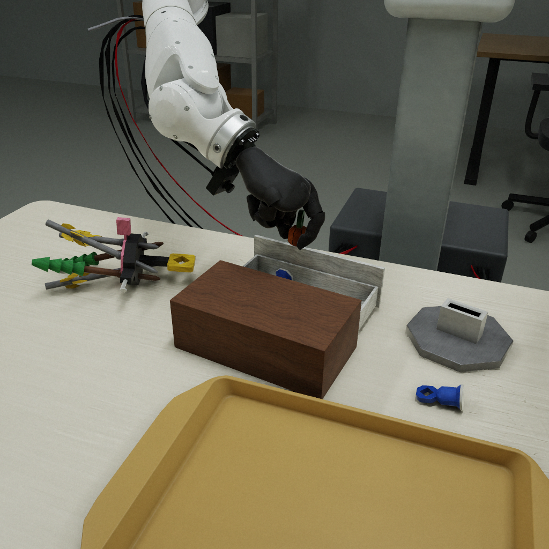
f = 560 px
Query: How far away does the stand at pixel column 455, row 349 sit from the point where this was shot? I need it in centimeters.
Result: 76.5 cm, roughly.
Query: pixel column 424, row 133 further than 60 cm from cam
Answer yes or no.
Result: Yes.
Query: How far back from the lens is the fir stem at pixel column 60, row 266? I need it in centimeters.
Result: The fir stem at pixel column 60, row 266 sits about 85.5 cm away.
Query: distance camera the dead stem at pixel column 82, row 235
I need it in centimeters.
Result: The camera is 88.6 cm from the dead stem at pixel column 82, row 235.
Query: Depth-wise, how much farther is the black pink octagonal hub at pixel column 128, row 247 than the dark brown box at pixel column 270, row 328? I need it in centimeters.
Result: Estimated 18.9 cm.
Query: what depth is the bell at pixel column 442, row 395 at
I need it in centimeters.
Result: 68.2 cm or so.
